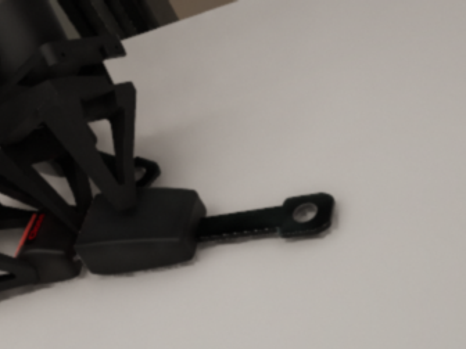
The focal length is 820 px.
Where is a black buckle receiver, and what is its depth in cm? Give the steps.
Pixel: (172, 229)
Edges: (77, 238), (335, 201)
Span in pixels = √((335 − 77)² + (238 − 201)²) = 261 px
Real span ≈ 15.7 cm
Depth = focal length × real span ÷ span in pixels = 820 × 15.7 ÷ 261 = 49.3 cm
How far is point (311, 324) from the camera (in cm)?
42.1
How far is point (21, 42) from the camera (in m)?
0.498
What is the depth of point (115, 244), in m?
0.496
